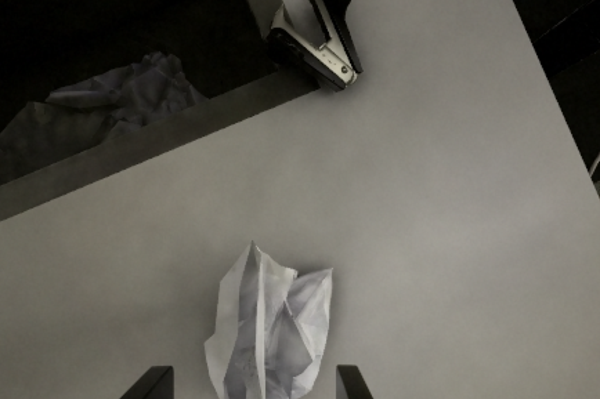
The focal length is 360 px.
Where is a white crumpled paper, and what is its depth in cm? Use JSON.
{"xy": [256, 383], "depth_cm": 16.2}
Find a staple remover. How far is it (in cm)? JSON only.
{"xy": [343, 55], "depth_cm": 20.6}
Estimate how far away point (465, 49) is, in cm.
22.2
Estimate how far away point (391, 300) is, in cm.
21.9
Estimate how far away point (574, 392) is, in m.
0.222
